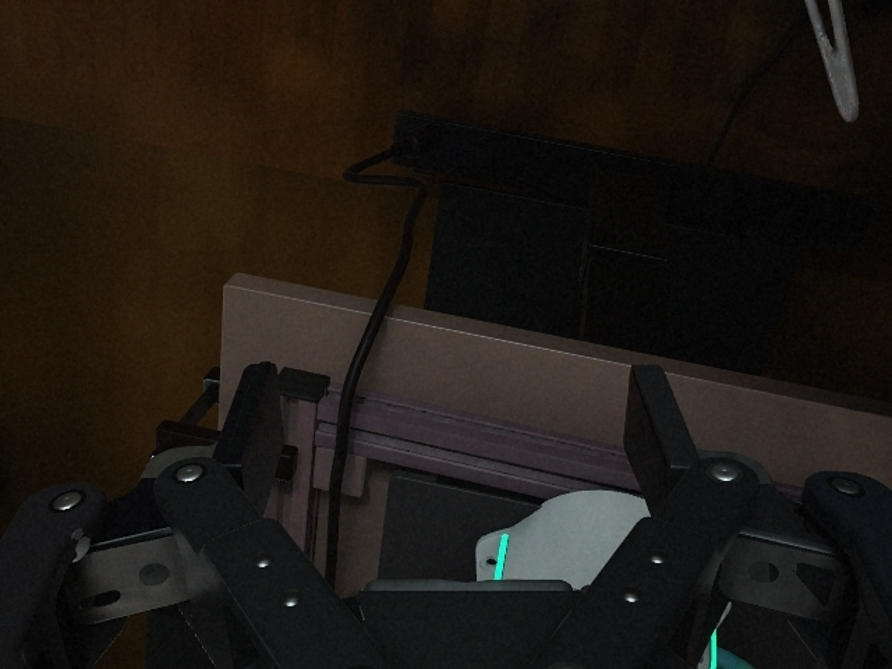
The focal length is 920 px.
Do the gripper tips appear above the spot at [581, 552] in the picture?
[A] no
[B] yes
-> [B]
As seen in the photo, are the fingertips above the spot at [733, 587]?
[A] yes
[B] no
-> [A]
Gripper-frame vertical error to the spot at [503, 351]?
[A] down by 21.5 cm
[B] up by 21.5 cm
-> [A]
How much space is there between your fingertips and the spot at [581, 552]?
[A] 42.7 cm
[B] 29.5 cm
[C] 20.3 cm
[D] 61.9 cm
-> [A]
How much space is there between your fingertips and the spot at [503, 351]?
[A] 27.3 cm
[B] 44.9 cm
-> [B]
